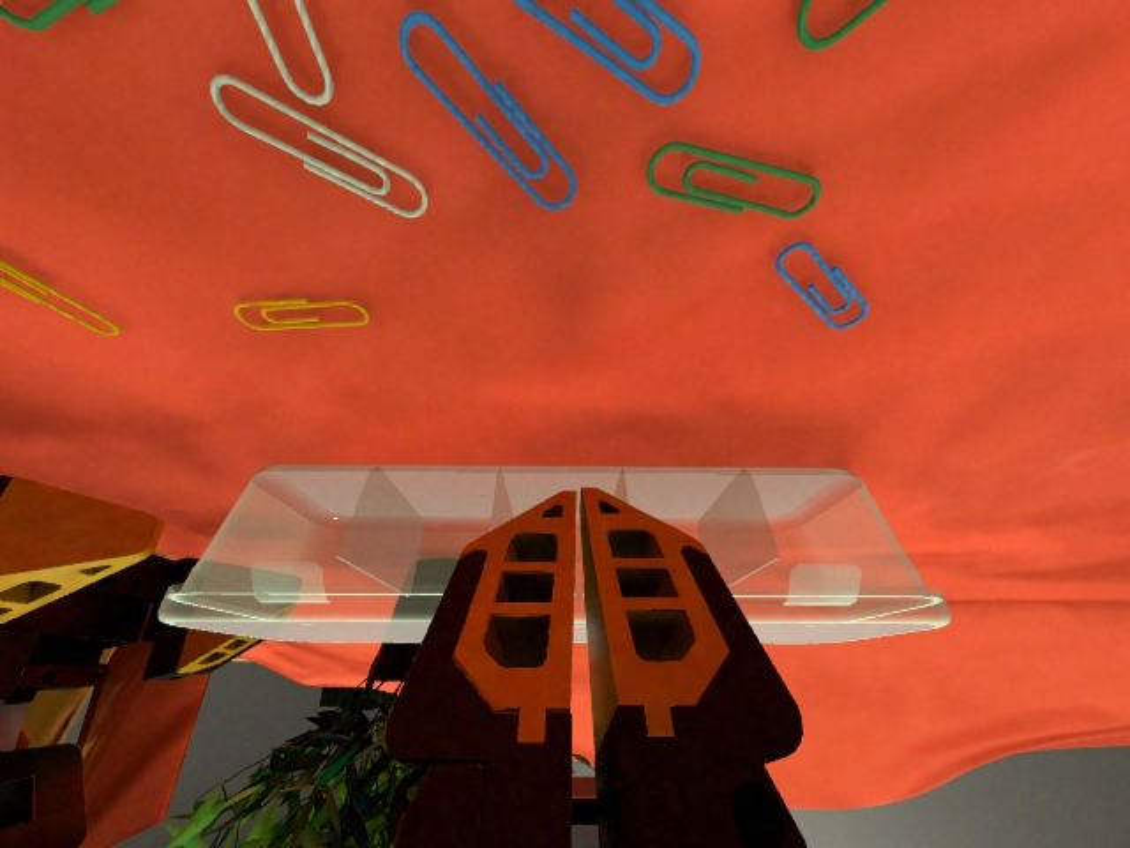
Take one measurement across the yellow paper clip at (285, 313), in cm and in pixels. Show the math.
Physical span ≈ 3.5 cm
Endpoints: (236, 316), (365, 310)
Apparent span = √((365 - 236)² + (316 - 310)²) = 129 px
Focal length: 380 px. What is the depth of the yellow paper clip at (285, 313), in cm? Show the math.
Depth = focal length × physical span / apparent span = 380 × 3.5 / 129 = 10.3 cm
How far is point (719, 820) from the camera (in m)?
0.045
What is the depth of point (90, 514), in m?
0.132
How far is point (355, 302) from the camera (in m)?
0.096
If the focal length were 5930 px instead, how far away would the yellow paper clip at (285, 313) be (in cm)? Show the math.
Depth = focal length × physical span / apparent span = 5930 × 3.5 / 129 = 160.9 cm
